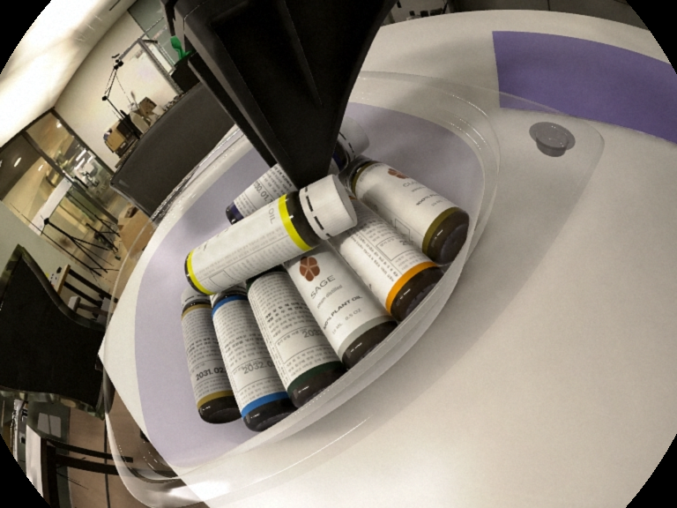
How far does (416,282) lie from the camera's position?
0.258 feet

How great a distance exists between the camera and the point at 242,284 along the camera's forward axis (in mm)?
131

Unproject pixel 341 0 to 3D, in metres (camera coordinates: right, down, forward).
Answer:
(0.001, -0.090, 0.063)

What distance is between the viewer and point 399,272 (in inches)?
3.27

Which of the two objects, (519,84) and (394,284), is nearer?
(394,284)

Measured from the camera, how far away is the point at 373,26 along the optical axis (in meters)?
0.067

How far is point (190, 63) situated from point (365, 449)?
7.04 inches

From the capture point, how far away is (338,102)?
0.088 meters

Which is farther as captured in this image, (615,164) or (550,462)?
(615,164)

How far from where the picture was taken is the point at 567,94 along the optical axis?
124 mm

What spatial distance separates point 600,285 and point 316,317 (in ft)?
0.389

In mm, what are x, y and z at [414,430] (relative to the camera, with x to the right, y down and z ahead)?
(27, 63, 77)

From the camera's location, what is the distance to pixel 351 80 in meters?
0.082

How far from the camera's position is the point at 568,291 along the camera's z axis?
3.01 inches

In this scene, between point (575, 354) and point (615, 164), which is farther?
point (615, 164)

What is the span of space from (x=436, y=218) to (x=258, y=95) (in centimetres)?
7.3

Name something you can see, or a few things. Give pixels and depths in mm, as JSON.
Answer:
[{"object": "white bottle", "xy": [286, 219], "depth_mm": 90}]

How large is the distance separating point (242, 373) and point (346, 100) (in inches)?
4.35
